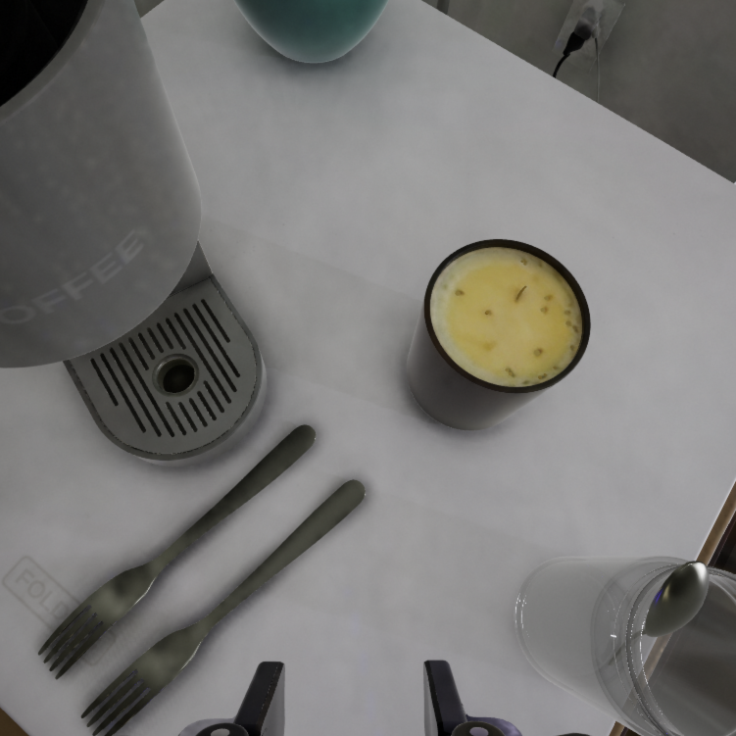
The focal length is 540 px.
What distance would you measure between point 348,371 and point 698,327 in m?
0.264

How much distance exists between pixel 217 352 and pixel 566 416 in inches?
9.45

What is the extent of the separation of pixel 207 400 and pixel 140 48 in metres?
0.232

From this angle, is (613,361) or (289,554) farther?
(613,361)

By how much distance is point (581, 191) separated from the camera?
1.439 ft

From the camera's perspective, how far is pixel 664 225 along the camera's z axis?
1.419ft

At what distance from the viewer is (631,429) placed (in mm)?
374

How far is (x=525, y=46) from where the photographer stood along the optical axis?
89.6 cm

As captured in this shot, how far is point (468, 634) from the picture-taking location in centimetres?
32.5

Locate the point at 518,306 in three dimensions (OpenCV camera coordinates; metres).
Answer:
(0.082, -0.033, 0.293)

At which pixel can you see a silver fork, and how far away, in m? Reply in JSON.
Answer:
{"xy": [171, 657], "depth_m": 0.297}

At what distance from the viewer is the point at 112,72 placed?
113 mm

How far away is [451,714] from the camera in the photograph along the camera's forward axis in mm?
126

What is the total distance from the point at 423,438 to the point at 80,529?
0.222 metres

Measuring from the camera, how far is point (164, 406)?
330mm

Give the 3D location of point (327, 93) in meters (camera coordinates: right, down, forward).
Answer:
(-0.034, -0.231, 0.456)

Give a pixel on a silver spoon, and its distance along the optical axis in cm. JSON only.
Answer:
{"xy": [686, 595], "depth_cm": 20.2}

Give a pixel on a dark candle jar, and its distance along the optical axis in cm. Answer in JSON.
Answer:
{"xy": [477, 373], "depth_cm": 27.8}

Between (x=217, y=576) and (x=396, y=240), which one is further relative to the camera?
(x=396, y=240)

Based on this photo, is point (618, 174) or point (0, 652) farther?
point (618, 174)
